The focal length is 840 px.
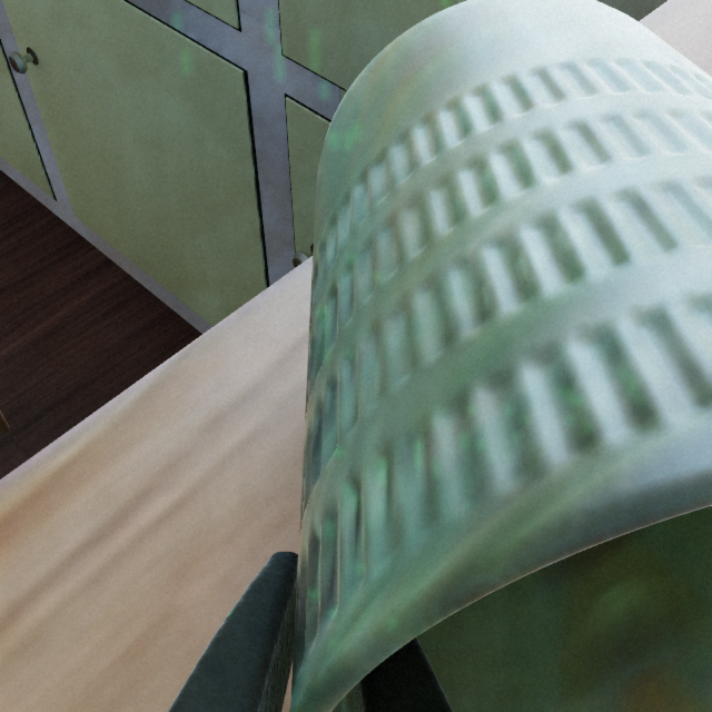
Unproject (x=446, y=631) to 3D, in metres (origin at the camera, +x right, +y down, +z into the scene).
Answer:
(0.019, 0.057, 0.176)

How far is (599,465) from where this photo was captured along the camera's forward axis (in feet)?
0.266

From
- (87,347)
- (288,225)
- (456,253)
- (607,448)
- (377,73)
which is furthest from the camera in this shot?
(87,347)

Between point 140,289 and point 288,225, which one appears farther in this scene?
point 140,289

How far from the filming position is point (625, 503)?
0.249 feet

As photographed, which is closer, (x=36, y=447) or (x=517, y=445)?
(x=517, y=445)

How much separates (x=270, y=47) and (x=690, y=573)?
68.8cm

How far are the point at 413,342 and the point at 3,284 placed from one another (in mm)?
1550

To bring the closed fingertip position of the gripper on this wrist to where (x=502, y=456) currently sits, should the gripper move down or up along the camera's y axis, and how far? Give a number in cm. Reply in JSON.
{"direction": "up", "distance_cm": 2.8}

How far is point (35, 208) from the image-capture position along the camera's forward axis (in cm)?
164.5

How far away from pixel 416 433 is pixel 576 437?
0.022 metres

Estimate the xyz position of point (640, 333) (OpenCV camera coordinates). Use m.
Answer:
(0.031, -0.002, 0.092)

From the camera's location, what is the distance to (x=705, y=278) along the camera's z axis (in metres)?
0.095

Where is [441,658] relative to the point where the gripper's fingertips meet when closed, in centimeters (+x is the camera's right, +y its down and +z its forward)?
(2.3, 2.2, 3.3)

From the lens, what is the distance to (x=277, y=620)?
12.3cm

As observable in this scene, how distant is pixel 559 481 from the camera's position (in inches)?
3.24

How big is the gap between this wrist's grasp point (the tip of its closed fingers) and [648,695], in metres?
0.083

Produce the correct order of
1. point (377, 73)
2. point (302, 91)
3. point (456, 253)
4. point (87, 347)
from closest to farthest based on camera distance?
point (456, 253) → point (377, 73) → point (302, 91) → point (87, 347)

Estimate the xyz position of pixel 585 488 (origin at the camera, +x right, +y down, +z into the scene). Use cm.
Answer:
(2.2, 1.3, 7.9)

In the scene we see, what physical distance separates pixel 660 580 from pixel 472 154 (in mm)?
110

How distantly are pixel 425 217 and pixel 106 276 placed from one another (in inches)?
58.33

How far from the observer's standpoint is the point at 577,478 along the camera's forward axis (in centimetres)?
8.1

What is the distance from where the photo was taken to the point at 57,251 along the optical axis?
61.85 inches

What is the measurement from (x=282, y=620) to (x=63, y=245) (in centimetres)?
157.3

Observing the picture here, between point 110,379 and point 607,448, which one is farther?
point 110,379

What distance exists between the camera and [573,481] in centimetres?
8.1

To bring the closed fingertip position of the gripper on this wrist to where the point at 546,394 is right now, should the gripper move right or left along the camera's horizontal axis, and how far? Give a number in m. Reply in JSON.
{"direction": "right", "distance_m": 0.027}
